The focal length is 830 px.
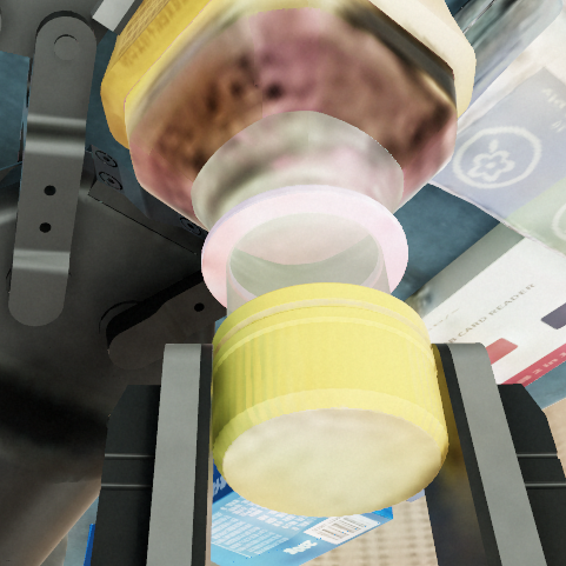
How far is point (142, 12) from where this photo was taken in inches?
6.18

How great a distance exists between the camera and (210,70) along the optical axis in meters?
0.134

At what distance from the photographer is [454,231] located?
39.8 cm

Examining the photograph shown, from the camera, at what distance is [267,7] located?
0.129 meters

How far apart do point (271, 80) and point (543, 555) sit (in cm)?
7.6

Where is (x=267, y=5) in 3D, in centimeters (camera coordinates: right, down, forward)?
(-0.2, -4.4, 12.9)

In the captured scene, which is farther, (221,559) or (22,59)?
(221,559)

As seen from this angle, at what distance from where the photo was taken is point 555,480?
0.110 metres

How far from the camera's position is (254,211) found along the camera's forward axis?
0.406 feet

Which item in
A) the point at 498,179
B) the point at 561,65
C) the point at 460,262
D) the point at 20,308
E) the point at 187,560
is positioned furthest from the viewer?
the point at 460,262

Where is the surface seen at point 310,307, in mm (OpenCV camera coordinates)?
(3, 3, 109)

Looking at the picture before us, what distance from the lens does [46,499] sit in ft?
0.634

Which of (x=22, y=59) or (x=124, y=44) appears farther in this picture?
(x=22, y=59)

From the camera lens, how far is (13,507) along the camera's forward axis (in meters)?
0.190

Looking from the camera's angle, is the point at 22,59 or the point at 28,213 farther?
the point at 22,59

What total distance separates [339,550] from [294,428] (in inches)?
40.03

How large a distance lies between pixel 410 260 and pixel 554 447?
0.303 metres

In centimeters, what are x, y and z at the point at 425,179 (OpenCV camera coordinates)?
(2.6, -1.9, 15.1)

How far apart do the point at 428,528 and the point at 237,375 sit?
1032 mm

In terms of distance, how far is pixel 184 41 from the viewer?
0.141m

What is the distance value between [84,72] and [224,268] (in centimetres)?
6.0

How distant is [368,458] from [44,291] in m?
0.098

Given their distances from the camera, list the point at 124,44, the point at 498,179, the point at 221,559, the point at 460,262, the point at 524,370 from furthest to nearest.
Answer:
the point at 221,559 > the point at 524,370 > the point at 460,262 > the point at 498,179 > the point at 124,44
